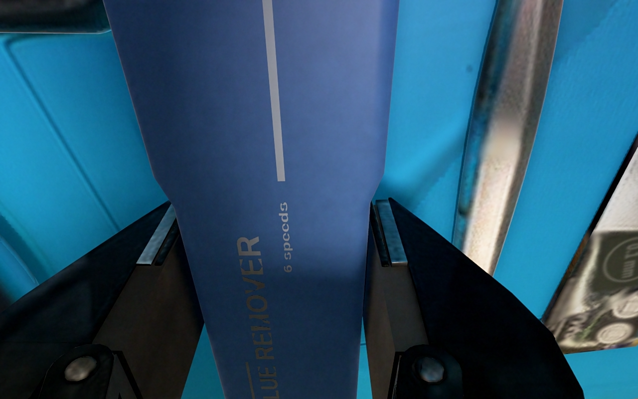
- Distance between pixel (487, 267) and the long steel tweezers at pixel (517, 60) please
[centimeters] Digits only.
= 5.9
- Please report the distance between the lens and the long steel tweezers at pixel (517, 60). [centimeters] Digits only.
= 8.1
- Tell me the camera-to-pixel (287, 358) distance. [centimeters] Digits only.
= 8.7
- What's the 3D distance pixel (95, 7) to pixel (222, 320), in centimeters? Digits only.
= 6.4
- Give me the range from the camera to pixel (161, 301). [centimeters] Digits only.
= 6.5
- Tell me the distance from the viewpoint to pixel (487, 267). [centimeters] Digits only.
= 11.3
